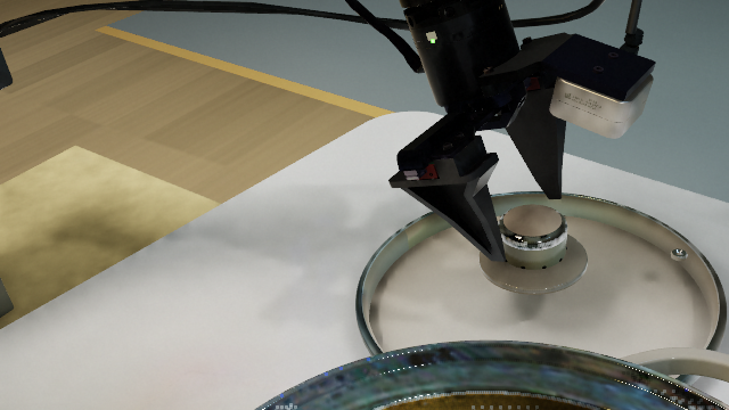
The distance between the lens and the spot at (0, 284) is 64.2 centimetres.
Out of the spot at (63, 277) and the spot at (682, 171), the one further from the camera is the spot at (682, 171).
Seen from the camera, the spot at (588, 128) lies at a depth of 43.5 centimetres.
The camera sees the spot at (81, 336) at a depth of 58.4 centimetres.
